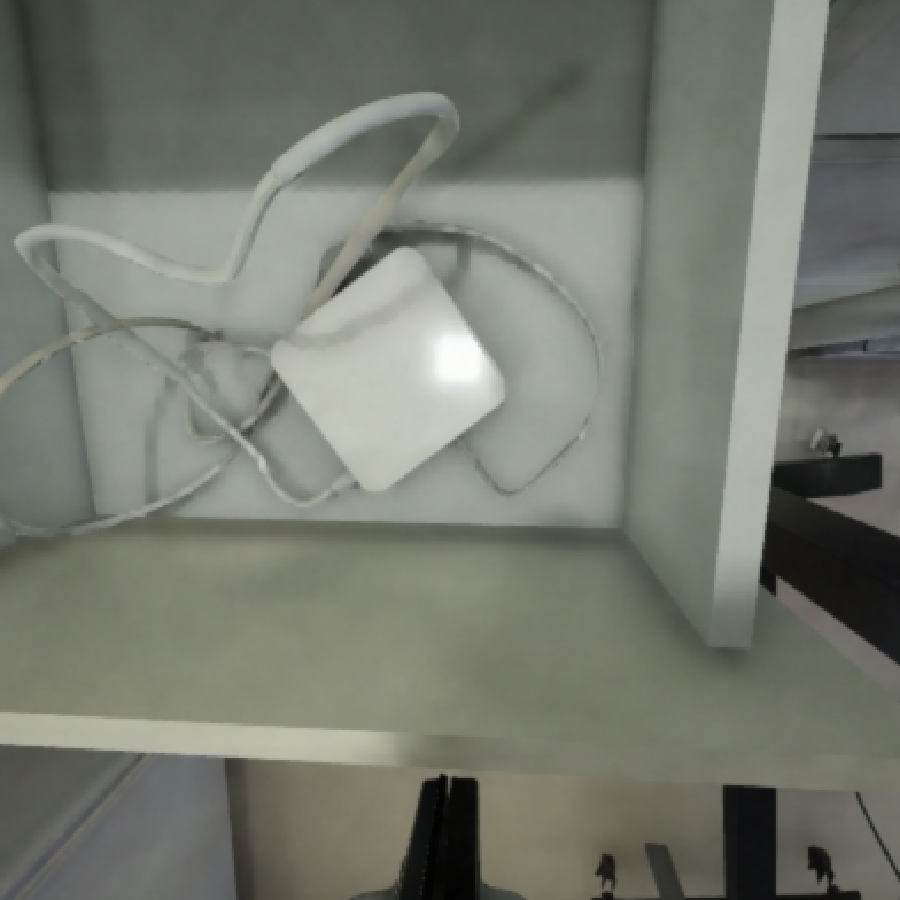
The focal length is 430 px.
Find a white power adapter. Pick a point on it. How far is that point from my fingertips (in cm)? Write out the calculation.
Where the fingertips would meet: pixel (450, 808), depth ≈ 11.6 cm
White power adapter: pixel (384, 402), depth ≈ 18.7 cm
Forward = object depth - fingertip depth = 18.7 - 11.6 = 7.1 cm
Right of the fingertips ≈ -3.4 cm
Down from the fingertips ≈ -11.6 cm
Distance = √(forward² + right² + down²) = √(7.1² + (-3.4)² + (-11.6)²) = 14.0 cm
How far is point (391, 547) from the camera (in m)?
0.215
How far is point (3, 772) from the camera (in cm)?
77.8
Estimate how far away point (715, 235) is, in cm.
12.6
